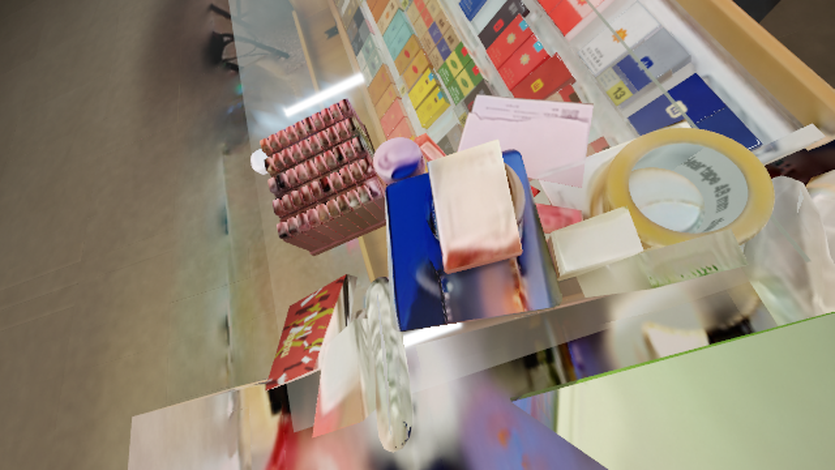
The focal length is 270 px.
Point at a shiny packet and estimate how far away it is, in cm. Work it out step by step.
Pixel: (397, 414)
Opposite edges: (374, 365), (406, 362)
Size in pixels = √((406 - 374)² + (365 - 362)²) = 32 px
Real size ≈ 3.0 cm
Depth = focal length × real size / size in pixels = 270 × 3.0 / 32 = 25.3 cm
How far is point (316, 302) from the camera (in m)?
0.267
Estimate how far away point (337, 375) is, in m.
0.234
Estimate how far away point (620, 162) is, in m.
0.231
